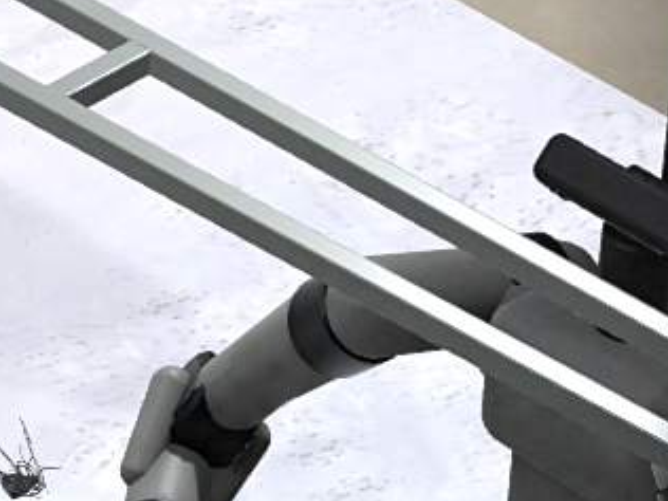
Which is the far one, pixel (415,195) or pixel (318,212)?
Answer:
pixel (318,212)
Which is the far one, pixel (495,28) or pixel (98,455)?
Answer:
pixel (495,28)
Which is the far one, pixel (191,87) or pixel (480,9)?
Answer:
pixel (480,9)
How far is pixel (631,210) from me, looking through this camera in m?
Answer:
approximately 3.65 metres
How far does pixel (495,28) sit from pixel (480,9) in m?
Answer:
approximately 0.05 metres
